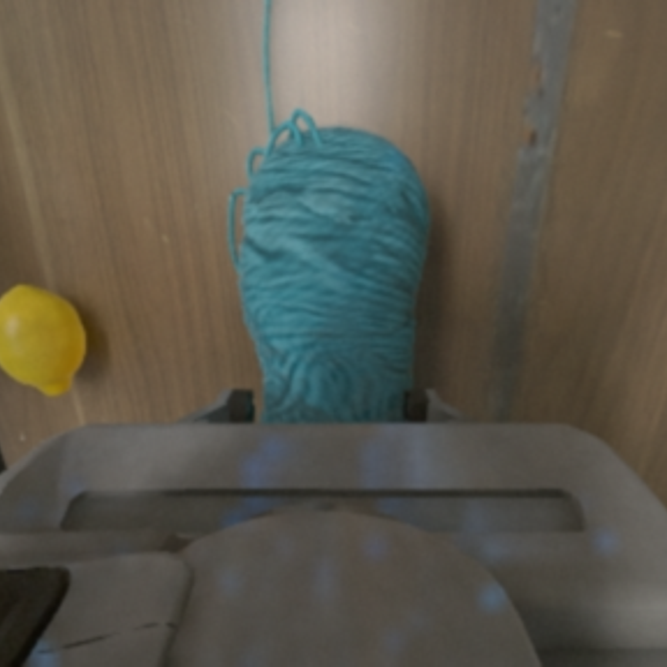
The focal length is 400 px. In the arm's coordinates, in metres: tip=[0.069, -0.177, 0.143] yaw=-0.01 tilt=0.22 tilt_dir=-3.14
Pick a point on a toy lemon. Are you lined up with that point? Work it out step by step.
Toy lemon: at (54, 350)
Spot straight below the gripper: (352, 350)
Offset right in the image ≈ -0.218 m
Offset up in the image ≈ -0.007 m
Image right, in the arm's axes = (cos(yaw), sin(yaw)) = (cos(-0.01), sin(-0.01)) = (1.000, -0.010)
Image up, in the arm's axes = (-sin(yaw), cos(yaw)) = (0.010, 1.000)
Move = offset right · image right + offset up · image up = -0.218 · (1.000, -0.010) + (-0.007) · (0.010, 1.000) = (-0.218, -0.005) m
Goal = tip + move = (0.069, -0.177) + (-0.218, -0.005) = (-0.149, -0.182) m
Length of the move = √((-0.218)² + (-0.005)²) = 0.218 m
Lined up (within 0.02 m)? 0.218 ≥ 0.02, so no
